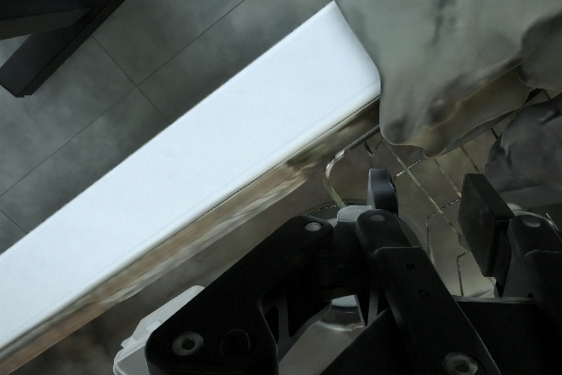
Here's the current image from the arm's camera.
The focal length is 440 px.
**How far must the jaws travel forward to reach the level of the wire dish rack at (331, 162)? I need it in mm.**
About 108 mm along the axis.

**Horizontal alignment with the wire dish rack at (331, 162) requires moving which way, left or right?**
Left for the wire dish rack at (331, 162).

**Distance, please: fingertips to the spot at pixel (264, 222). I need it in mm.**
Around 367 mm, I'd say.

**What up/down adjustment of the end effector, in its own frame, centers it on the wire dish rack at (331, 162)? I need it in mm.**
Move 30 mm down.

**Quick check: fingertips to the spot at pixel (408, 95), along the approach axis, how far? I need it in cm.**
8.9 cm forward.

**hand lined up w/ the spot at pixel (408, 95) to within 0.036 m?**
Yes

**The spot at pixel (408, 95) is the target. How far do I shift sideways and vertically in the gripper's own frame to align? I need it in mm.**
Move 6 mm right and 18 mm up.

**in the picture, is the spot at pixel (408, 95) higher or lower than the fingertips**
In the picture, the spot at pixel (408, 95) appears higher than the fingertips.

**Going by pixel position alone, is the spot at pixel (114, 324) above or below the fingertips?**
The spot at pixel (114, 324) appears below the fingertips in the frame.

